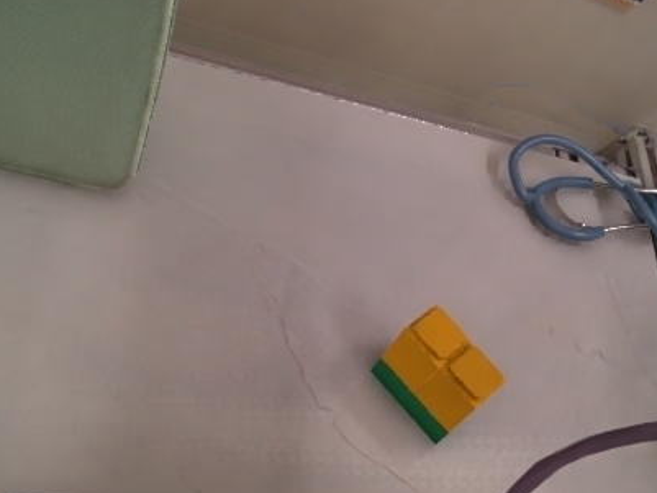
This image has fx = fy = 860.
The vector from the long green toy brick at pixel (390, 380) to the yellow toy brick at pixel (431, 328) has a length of 54mm.
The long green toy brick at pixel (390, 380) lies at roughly 549mm from the camera.
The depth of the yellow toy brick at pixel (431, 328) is 516mm.
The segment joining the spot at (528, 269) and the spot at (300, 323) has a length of 196mm.
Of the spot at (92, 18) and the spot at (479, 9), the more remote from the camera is the spot at (479, 9).
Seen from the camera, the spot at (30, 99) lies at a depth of 507mm.
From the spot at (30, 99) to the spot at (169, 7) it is 113mm.
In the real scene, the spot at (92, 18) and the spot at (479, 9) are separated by 347mm, point to point.
